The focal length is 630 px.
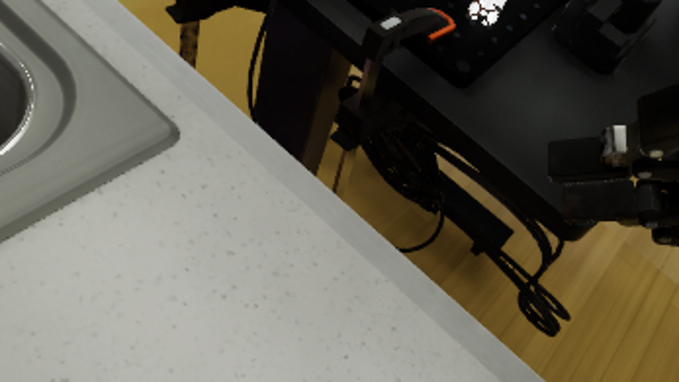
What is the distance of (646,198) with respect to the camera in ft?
1.040

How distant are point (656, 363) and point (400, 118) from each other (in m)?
1.170

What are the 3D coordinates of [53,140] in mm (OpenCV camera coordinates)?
(-150, -28, 354)

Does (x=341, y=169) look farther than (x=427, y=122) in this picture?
Yes

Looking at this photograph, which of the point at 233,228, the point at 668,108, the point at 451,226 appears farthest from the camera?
the point at 451,226

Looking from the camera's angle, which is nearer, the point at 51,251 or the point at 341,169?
the point at 51,251

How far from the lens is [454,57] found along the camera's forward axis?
50.6cm

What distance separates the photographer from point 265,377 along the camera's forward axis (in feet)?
1.013

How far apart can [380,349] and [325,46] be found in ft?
1.073

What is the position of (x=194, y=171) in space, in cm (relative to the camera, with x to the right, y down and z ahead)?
(-8.0, -1.1, 36.7)

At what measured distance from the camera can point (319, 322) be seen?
1.086 feet

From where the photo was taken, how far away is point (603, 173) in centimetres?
28.7

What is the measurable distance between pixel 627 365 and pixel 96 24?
4.463 ft

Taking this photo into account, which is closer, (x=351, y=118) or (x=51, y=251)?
(x=51, y=251)

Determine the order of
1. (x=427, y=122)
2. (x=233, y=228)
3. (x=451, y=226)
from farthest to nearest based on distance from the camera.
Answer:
1. (x=451, y=226)
2. (x=427, y=122)
3. (x=233, y=228)

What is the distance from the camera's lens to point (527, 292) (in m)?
0.596

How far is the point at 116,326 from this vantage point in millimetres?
307

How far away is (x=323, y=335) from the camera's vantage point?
32.7 centimetres

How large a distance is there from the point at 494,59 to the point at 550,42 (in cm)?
8.7

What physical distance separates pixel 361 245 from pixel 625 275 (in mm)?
1389

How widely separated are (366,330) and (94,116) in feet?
0.626

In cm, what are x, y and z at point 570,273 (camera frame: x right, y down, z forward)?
(56.7, 20.2, 150.3)

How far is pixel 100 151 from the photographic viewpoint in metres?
0.355
